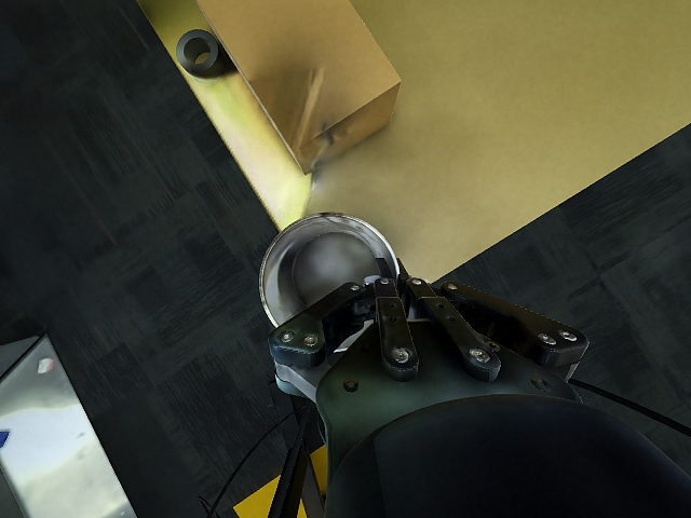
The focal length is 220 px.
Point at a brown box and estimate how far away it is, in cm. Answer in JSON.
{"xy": [322, 109], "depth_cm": 20.9}
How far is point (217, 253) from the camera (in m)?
0.941
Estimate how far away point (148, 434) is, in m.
0.938
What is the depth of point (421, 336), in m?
0.089
